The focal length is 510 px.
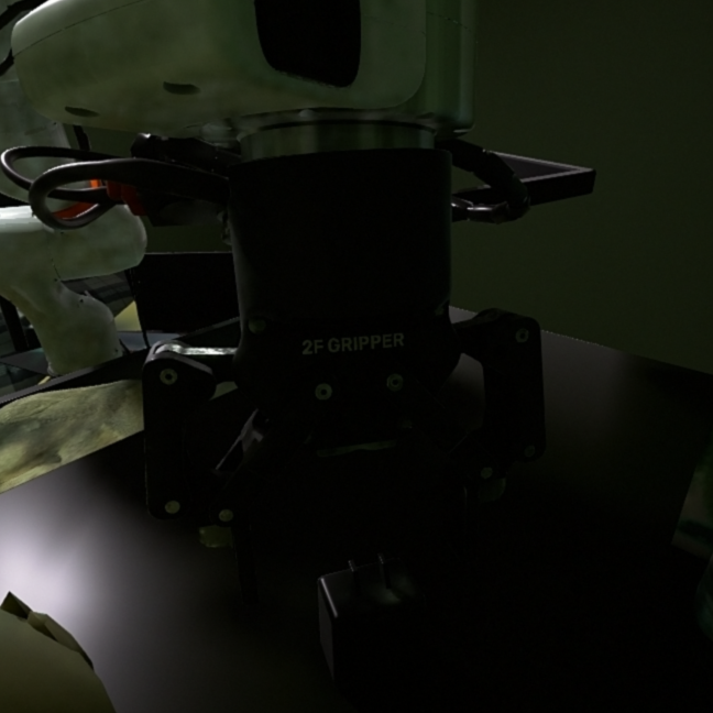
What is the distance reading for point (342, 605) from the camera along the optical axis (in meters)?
0.203

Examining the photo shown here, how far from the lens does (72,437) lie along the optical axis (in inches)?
19.04

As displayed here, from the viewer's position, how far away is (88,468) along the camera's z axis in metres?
0.351

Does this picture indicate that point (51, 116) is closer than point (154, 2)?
No

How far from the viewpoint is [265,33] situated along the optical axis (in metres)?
0.089

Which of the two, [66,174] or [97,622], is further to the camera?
[97,622]

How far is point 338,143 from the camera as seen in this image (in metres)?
0.138

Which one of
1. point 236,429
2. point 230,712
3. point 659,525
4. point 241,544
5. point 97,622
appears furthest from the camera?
point 236,429

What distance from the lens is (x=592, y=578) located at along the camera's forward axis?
0.269m

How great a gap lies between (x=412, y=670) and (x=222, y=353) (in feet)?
0.535

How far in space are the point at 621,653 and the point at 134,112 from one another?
0.277 metres

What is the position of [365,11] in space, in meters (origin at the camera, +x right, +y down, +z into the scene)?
(0.002, -0.075, 0.112)

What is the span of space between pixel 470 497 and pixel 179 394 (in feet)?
0.391

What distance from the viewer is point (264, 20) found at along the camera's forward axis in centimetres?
8.8

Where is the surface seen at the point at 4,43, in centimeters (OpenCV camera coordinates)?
(-30.9, -27.5, 43.3)

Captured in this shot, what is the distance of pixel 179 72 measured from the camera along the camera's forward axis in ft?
0.288

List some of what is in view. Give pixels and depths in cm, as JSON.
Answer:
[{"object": "black charger", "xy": [362, 620], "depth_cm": 19.9}]

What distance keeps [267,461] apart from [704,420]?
371 millimetres
